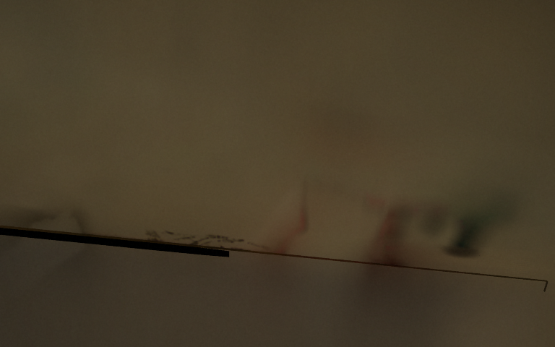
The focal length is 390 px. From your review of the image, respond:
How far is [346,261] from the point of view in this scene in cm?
58.7

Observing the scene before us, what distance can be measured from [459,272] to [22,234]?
0.701 meters

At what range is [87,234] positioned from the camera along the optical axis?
633mm

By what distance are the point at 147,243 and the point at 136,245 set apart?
21 mm

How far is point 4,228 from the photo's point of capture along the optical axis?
2.135 ft

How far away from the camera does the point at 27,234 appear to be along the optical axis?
649 millimetres

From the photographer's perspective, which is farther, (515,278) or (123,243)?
(123,243)

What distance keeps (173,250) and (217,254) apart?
0.239 feet

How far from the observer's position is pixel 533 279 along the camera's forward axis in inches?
22.07

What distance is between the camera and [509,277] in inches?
22.12

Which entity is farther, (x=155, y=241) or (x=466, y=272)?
(x=155, y=241)

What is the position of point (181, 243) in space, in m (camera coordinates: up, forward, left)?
(-0.112, 0.617, 0.152)

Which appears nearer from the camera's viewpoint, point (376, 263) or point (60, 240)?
point (376, 263)

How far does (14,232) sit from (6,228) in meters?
0.013

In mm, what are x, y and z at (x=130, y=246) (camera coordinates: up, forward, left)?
(-120, 632, 240)

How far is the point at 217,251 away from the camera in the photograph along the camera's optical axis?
61.4cm

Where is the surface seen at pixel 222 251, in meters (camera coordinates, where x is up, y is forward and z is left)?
(-0.123, 0.613, 0.088)

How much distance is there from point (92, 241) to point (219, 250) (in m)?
0.215

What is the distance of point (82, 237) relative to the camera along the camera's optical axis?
63.7 cm

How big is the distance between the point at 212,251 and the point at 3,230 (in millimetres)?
362

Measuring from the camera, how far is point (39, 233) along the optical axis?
64.5 centimetres
